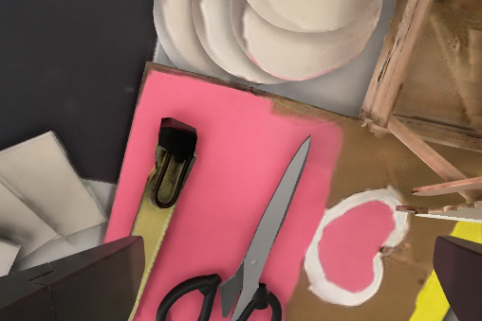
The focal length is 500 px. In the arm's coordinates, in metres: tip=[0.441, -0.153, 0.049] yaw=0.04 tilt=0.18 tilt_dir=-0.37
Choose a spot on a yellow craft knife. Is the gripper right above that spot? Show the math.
Yellow craft knife: at (166, 188)
Going straight down, the gripper lands at: (233, 101)
Gap right in the picture ≈ -0.039 m
Gap up in the picture ≈ -0.044 m
Picture right, in the arm's axes = (cos(yaw), sin(yaw)) = (cos(0.04), sin(0.04)) = (0.999, 0.040)
Picture up, in the arm's axes = (-sin(yaw), cos(yaw)) = (-0.040, 0.999)
Move = gap right · picture right + gap up · picture up = -0.039 · (0.999, 0.040) + (-0.044) · (-0.040, 0.999) = (-0.037, -0.046) m
Goal = tip + move = (0.441, -0.153) + (-0.037, -0.046) = (0.404, -0.199) m
Length of the move = √((-0.037)² + (-0.046)²) = 0.059 m
Lined up (within 0.02 m)? 0.059 ≥ 0.02, so no
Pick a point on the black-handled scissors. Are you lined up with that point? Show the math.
Black-handled scissors: at (262, 240)
Going straight down, the gripper lands at: (233, 101)
Gap right in the picture ≈ 0.015 m
Gap up in the picture ≈ -0.088 m
Picture right, in the arm's axes = (cos(yaw), sin(yaw)) = (cos(0.04), sin(0.04)) = (0.999, 0.040)
Picture up, in the arm's axes = (-sin(yaw), cos(yaw)) = (-0.040, 0.999)
Move = gap right · picture right + gap up · picture up = 0.015 · (0.999, 0.040) + (-0.088) · (-0.040, 0.999) = (0.019, -0.087) m
Goal = tip + move = (0.441, -0.153) + (0.019, -0.087) = (0.460, -0.240) m
Length of the move = √(0.019² + (-0.087)²) = 0.089 m
Lined up (within 0.02 m)? 0.089 ≥ 0.02, so no
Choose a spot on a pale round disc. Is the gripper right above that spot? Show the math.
Pale round disc: at (259, 40)
Going straight down, the gripper lands at: (233, 101)
Gap right in the picture ≈ 0.011 m
Gap up in the picture ≈ 0.035 m
Picture right, in the arm's axes = (cos(yaw), sin(yaw)) = (cos(0.04), sin(0.04)) = (0.999, 0.040)
Picture up, in the arm's axes = (-sin(yaw), cos(yaw)) = (-0.040, 0.999)
Move = gap right · picture right + gap up · picture up = 0.011 · (0.999, 0.040) + 0.035 · (-0.040, 0.999) = (0.010, 0.035) m
Goal = tip + move = (0.441, -0.153) + (0.010, 0.035) = (0.451, -0.118) m
Length of the move = √(0.010² + 0.035²) = 0.036 m
Lined up (within 0.02 m)? 0.036 ≥ 0.02, so no
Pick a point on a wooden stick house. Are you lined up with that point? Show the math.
Wooden stick house: at (439, 66)
Going straight down, the gripper lands at: (233, 101)
Gap right in the picture ≈ 0.121 m
Gap up in the picture ≈ 0.011 m
Picture right, in the arm's axes = (cos(yaw), sin(yaw)) = (cos(0.04), sin(0.04)) = (0.999, 0.040)
Picture up, in the arm's axes = (-sin(yaw), cos(yaw)) = (-0.040, 0.999)
Move = gap right · picture right + gap up · picture up = 0.121 · (0.999, 0.040) + 0.011 · (-0.040, 0.999) = (0.120, 0.016) m
Goal = tip + move = (0.441, -0.153) + (0.120, 0.016) = (0.561, -0.137) m
Length of the move = √(0.120² + 0.016²) = 0.121 m
Lined up (within 0.02 m)? 0.121 ≥ 0.02, so no
